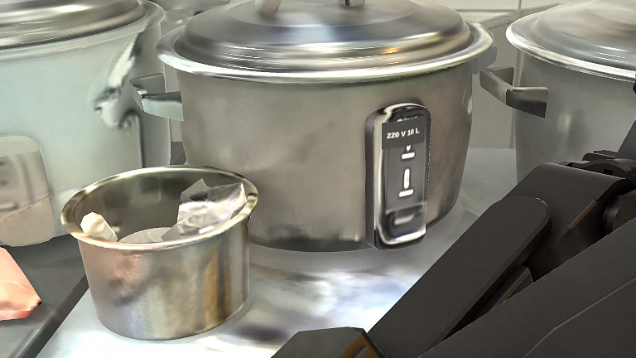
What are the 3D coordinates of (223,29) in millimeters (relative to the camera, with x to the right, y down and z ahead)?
(-115, -181, 893)

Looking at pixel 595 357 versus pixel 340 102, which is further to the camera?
pixel 340 102

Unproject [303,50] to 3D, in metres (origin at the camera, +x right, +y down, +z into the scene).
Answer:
(-0.016, -0.140, 0.809)

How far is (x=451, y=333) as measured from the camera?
1.292 feet

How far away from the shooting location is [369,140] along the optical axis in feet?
2.71

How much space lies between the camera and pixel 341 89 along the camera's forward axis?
0.81 meters

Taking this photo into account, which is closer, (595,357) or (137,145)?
(595,357)

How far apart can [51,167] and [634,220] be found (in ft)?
2.50

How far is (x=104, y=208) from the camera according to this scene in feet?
2.84

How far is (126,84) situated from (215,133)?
167 millimetres

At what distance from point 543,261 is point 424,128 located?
0.42 meters

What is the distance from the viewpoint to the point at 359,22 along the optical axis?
2.859 feet

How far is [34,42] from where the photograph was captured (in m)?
0.88

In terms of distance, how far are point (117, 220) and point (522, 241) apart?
1.904 ft

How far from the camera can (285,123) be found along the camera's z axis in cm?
82.9

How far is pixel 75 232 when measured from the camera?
747mm

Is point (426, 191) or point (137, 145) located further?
point (137, 145)
